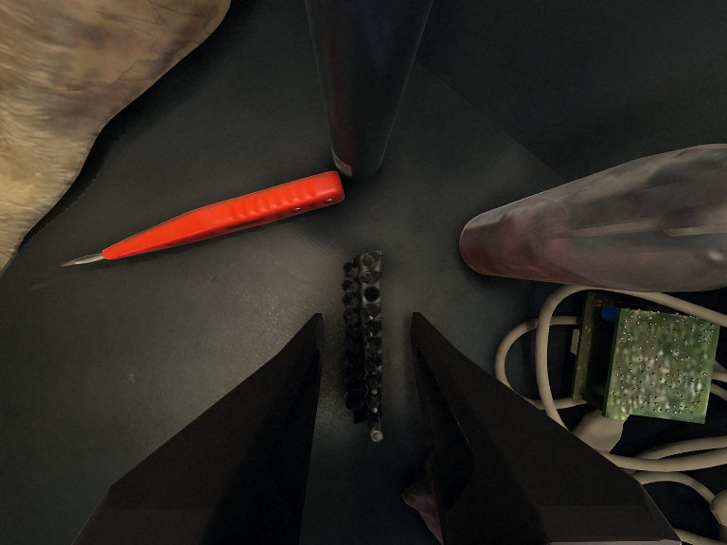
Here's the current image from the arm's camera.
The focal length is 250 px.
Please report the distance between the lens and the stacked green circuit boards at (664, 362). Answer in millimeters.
108 millimeters
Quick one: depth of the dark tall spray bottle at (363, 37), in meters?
0.046 meters
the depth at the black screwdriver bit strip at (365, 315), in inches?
4.5 inches
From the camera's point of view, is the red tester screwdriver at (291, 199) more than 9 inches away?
no
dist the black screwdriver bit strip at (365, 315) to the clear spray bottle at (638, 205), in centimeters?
9.0 centimeters
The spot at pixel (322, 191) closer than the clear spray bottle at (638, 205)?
no
